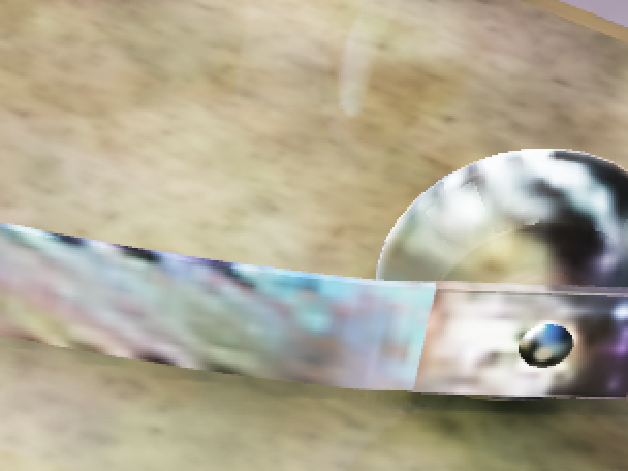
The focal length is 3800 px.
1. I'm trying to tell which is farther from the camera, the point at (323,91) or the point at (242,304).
The point at (323,91).
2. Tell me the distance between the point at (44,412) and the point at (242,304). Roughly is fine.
3cm.
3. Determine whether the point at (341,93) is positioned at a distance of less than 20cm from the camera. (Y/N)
N.
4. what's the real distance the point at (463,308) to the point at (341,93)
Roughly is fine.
8cm.
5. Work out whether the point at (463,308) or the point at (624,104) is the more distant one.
The point at (624,104).
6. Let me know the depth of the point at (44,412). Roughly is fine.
44cm.
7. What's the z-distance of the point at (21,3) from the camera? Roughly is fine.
51cm.
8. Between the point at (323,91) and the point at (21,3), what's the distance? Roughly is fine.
4cm.
